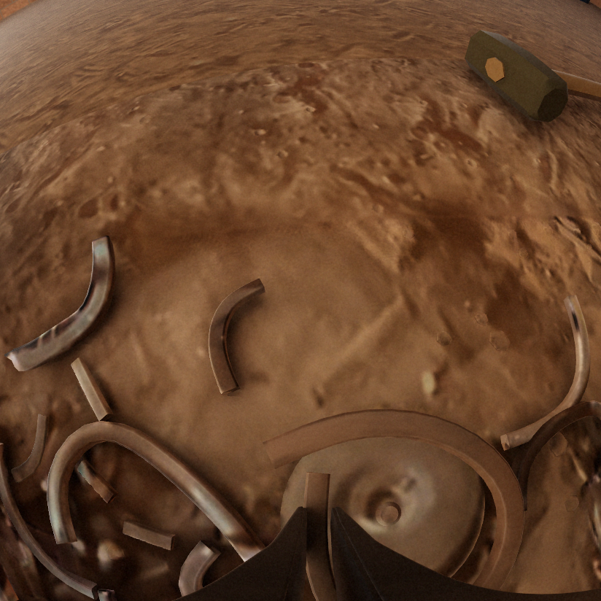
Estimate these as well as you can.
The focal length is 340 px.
1. How much distance separates the camera from the sledgehammer at pixel <523, 76>, in cm?
22.7 centimetres
2. Measure how far pixel <327, 297> and the sledgehammer at pixel <523, 76> are from each other. I need it in cm.
28.9 centimetres
3. Of the two, pixel <327, 297> and pixel <402, 548>, which one is farther back?
pixel <327, 297>
4. what is distance between pixel <402, 548> and pixel <518, 62>
I need it in cm.
39.5 centimetres
5. If I'm looking through this camera, how far away is pixel <363, 295>, in cm?
19.2 centimetres
6. Pixel <84, 375> and pixel <483, 286>: which one is nearer to the camera?
pixel <84, 375>
7. For this image, determine the depth of pixel <518, 62>. I need it in cm.
22.8 centimetres
8. Pixel <111, 592> is how far from the camera, in cm?
10.7 centimetres
